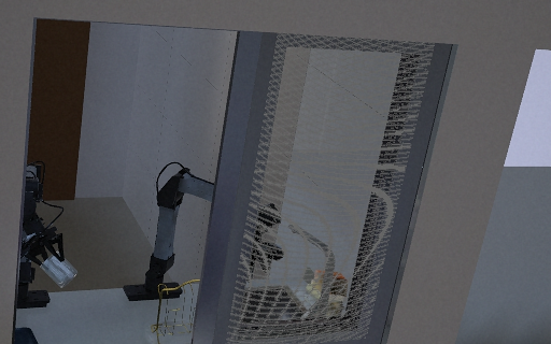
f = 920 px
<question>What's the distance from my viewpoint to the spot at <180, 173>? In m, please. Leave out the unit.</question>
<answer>3.06</answer>
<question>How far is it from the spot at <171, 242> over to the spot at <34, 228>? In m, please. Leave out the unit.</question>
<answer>0.57</answer>
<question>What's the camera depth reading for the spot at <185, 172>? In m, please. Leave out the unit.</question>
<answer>3.03</answer>
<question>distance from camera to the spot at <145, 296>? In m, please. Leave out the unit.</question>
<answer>3.15</answer>
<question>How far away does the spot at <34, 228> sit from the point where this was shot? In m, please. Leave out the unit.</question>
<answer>2.66</answer>
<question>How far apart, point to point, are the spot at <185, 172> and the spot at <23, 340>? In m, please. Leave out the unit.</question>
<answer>0.74</answer>
